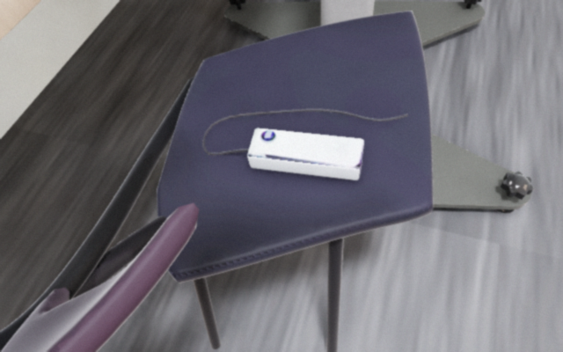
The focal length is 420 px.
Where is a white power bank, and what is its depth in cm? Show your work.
Location: (336, 164)
Edge pixels: (249, 146), (362, 159)
Size in the image = sqrt((362 - 249)**2 + (159 - 146)**2) = 114 px
True size ~ 15.4 cm
Distance from the camera = focal length * true size / size in the image = 420 * 15.4 / 114 = 56.7 cm
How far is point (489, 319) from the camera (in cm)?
86.5
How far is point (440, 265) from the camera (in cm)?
93.7
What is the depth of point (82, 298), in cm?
33.4
